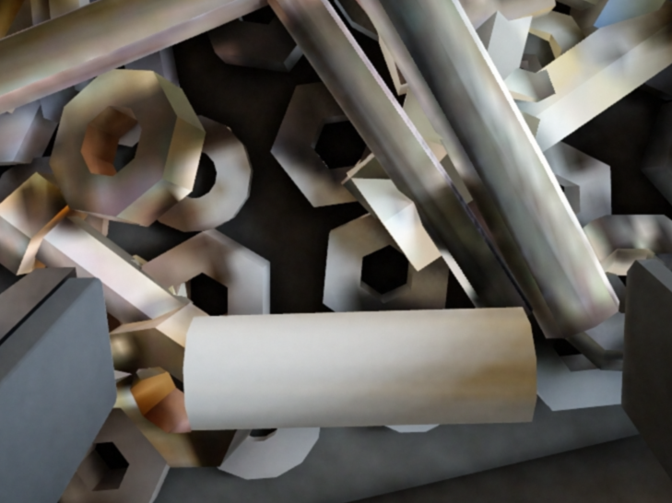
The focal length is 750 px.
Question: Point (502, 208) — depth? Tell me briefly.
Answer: Looks like 3.4 inches.

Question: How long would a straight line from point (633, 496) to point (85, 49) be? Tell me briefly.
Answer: Roughly 3.3 inches.

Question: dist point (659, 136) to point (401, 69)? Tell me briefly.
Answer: About 1.5 inches apart.

